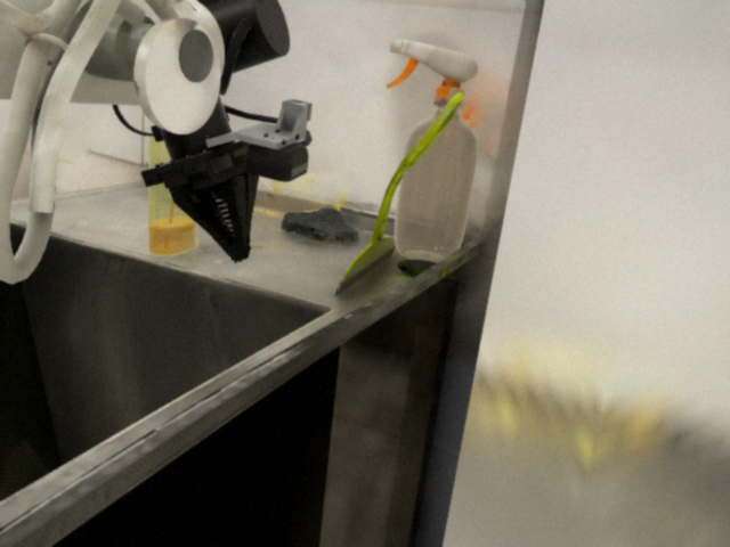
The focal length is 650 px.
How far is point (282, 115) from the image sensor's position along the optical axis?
53.1cm

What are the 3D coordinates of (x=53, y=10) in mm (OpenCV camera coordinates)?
(-116, -98, 241)

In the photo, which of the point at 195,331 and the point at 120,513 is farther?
the point at 195,331

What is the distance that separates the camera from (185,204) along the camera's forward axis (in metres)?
0.563

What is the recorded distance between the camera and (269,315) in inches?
24.42

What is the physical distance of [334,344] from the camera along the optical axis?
0.503 metres

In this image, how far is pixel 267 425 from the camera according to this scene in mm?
511

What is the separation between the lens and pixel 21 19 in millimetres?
228

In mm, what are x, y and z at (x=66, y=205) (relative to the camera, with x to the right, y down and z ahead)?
(-394, -90, 852)

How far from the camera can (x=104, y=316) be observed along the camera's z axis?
728 millimetres

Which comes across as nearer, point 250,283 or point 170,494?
point 170,494

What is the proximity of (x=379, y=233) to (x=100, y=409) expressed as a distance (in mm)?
392

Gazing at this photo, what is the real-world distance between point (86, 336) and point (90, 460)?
0.448 m

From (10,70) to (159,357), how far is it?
1.564ft

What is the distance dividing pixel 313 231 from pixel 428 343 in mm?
207

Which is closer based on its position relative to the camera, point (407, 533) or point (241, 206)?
point (241, 206)

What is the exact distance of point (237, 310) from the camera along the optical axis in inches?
25.09
